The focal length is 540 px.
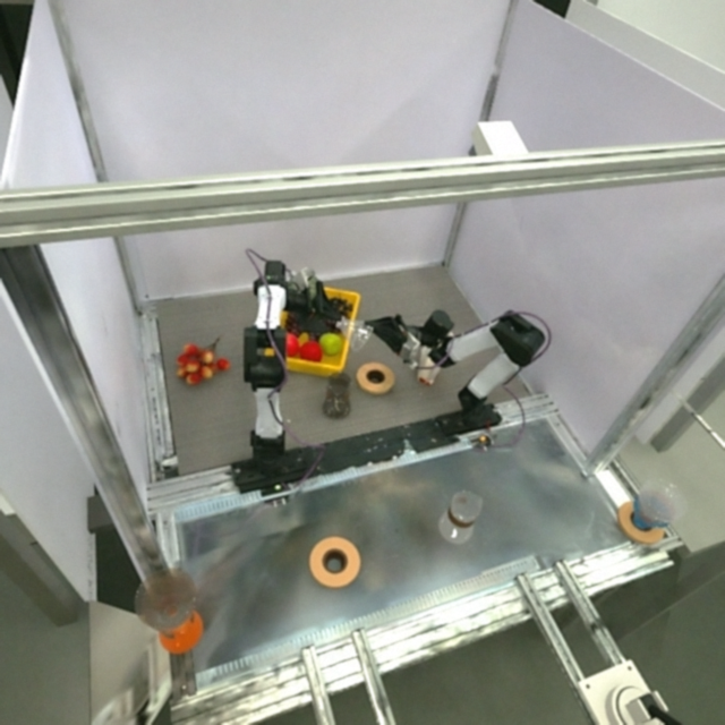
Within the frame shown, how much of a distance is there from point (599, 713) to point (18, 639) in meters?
1.22

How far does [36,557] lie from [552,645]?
3.566ft

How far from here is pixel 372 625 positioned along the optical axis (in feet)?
4.00

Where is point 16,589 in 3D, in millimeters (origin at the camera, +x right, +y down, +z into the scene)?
(-769, 505, 1193)

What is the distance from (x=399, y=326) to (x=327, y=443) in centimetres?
39.2

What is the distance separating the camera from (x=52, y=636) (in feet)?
3.73

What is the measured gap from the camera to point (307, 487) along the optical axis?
143.9 cm

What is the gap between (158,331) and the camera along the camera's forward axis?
1828 mm

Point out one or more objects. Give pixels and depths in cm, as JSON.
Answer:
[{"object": "wooden ring stand", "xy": [384, 378], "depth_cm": 169.6}, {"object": "clear dripper", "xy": [351, 330], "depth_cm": 149.1}, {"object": "colourless carafe", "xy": [461, 518], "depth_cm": 129.3}]

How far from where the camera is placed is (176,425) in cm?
153.2

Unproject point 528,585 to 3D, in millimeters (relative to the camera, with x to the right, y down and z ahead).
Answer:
(402, 539, 1300)

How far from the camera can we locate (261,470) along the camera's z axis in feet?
4.66

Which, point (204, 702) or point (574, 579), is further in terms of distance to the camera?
point (574, 579)

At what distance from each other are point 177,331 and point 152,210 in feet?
4.29

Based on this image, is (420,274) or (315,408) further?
(420,274)

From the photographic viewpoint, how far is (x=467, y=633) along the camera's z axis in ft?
4.07

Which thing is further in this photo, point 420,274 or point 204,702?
point 420,274

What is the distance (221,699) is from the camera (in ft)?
3.60
